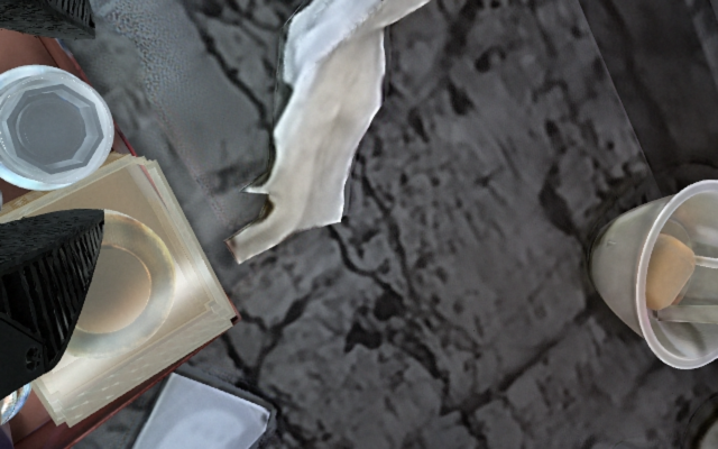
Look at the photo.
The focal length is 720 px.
- If the gripper were to line up with the point at (490, 228), would it shift left or right?
= right
- how far to the crumpled white tissue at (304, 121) from the fingertips
Use inches. Number only.
= 6.2
- How far left/right must the TCP travel to sit in line with the point at (498, 156) (inches)? Number only. Use signs: + is left.
= -5.1
